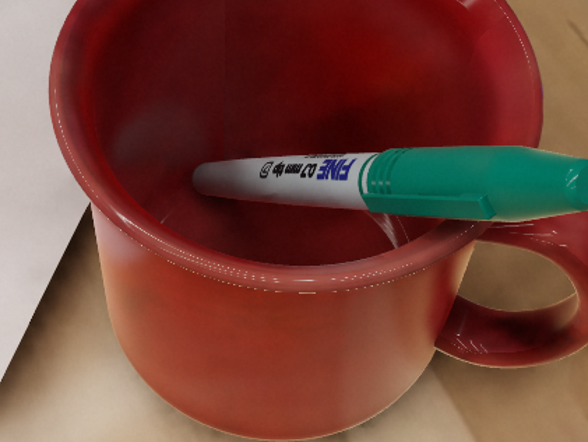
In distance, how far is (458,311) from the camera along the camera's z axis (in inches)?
10.03

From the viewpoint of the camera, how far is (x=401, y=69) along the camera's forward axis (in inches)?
9.91

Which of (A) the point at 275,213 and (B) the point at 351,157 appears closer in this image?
(B) the point at 351,157

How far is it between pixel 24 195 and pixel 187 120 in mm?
48

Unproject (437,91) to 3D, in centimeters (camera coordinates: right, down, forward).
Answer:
(3.0, -2.7, 24.6)

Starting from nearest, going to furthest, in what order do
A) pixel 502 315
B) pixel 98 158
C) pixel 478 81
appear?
pixel 98 158
pixel 478 81
pixel 502 315

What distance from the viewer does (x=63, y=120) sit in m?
0.201

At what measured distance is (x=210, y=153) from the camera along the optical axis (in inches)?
11.26

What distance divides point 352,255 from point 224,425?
5.7cm

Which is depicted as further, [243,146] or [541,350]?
[243,146]

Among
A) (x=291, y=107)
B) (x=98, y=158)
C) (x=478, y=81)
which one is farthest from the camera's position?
(x=291, y=107)

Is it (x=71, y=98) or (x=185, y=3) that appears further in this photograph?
(x=185, y=3)

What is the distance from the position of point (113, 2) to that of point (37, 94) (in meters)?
0.091

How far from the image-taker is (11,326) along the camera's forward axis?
10.00 inches

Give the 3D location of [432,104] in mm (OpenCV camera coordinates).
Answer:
(30, -25, 250)

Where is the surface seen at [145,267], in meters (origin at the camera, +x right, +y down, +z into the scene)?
(-0.027, 0.008, 0.208)

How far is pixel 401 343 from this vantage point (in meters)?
0.228

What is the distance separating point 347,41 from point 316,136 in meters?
0.036

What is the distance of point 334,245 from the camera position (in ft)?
0.926

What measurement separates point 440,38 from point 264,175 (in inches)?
1.81

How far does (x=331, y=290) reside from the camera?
0.614 ft

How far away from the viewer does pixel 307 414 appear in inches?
9.49

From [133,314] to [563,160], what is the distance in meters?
0.101
